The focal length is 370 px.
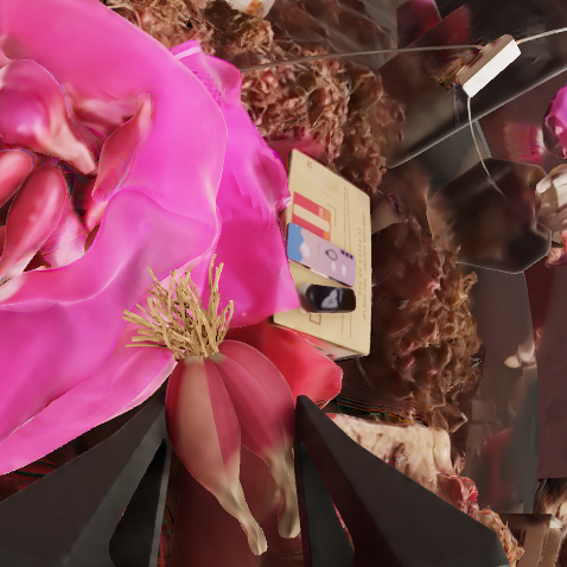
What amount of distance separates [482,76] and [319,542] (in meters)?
0.926

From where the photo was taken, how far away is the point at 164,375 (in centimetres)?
24.1

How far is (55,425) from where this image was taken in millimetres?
154

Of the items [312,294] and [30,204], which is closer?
[30,204]

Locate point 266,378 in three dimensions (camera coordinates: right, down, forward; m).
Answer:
(-0.005, 0.027, 0.101)

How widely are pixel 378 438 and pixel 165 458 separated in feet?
1.453

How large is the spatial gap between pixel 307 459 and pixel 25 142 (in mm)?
165

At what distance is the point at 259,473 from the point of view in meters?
0.378

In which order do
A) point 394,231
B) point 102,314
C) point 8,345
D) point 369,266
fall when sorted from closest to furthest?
point 8,345 → point 102,314 → point 369,266 → point 394,231

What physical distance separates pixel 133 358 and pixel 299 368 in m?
0.332

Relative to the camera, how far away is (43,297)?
0.109m

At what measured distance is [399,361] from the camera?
2.645 feet

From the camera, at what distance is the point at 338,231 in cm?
73.9

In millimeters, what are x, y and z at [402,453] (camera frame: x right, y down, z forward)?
(180, 243, 479)

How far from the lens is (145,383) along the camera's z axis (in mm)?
210

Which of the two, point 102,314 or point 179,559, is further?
point 179,559

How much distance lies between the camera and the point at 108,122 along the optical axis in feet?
0.564

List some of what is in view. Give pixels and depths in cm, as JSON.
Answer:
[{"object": "shallot", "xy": [21, 88], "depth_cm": 11.3}]
